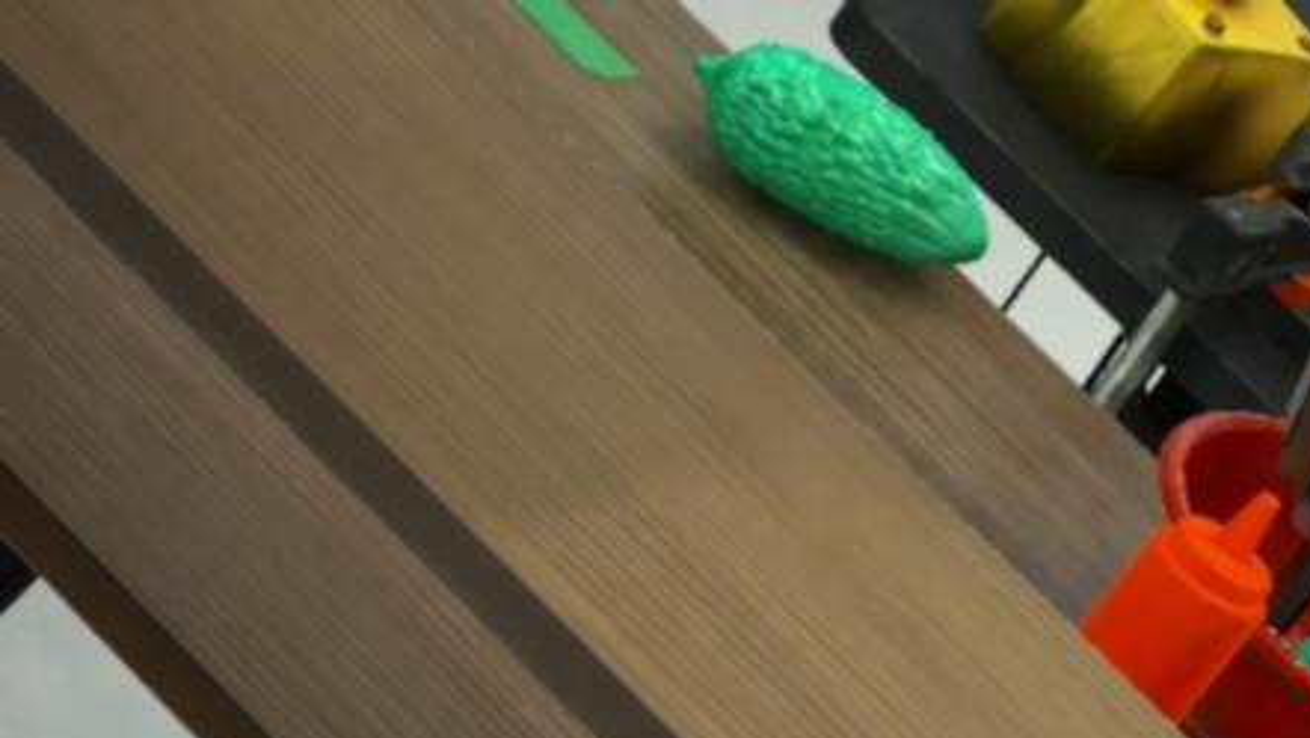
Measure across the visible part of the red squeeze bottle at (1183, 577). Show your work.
Physical size ≈ 3.4 cm
Edge pixels: (1143, 545), (1250, 631)
Apparent size = √((1250 - 1143)² + (631 - 545)²) = 137 px
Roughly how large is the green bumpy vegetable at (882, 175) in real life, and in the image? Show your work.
Physical size ≈ 9.5 cm
Edge pixels: (700, 76), (989, 234)
Apparent size = √((989 - 700)² + (234 - 76)²) = 329 px
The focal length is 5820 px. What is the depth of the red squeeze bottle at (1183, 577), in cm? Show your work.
Depth = focal length × physical size / apparent size = 5820 × 3.4 / 137 = 144.4 cm
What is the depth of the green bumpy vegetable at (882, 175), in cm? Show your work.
Depth = focal length × physical size / apparent size = 5820 × 9.5 / 329 = 168.1 cm
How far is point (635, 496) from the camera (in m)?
1.204
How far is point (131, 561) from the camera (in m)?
1.328
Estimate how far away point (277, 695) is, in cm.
132.1
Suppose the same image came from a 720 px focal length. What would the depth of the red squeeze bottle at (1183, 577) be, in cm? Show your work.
Depth = focal length × physical size / apparent size = 720 × 3.4 / 137 = 17.9 cm
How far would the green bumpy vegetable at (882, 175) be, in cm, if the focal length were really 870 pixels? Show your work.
Depth = focal length × physical size / apparent size = 870 × 9.5 / 329 = 25.1 cm
